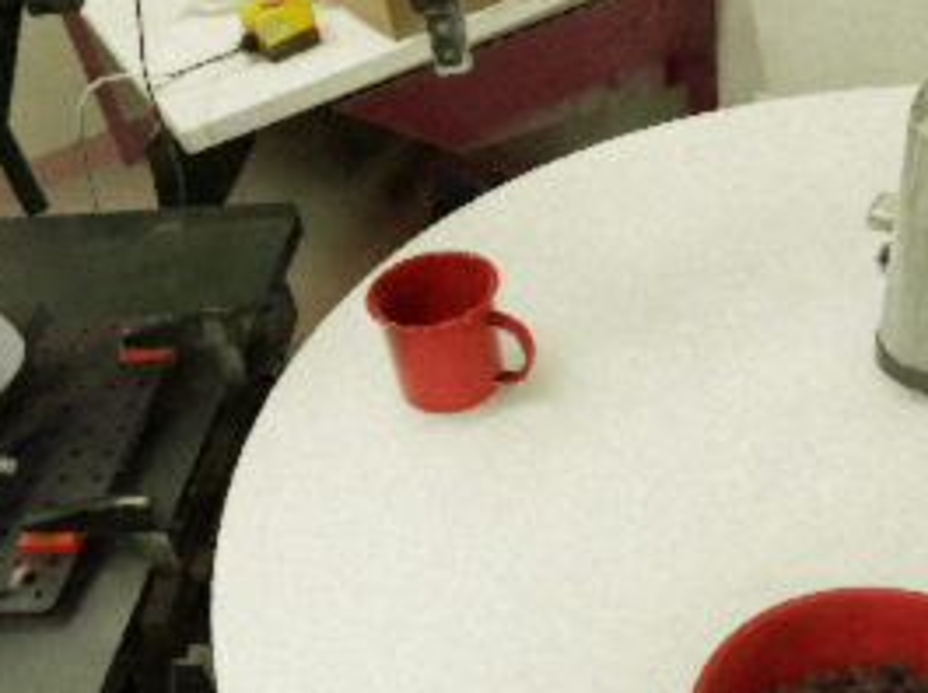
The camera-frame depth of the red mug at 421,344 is 64.9 cm.
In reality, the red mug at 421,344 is 8.2 cm wide.
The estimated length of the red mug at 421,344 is 11.6 cm.
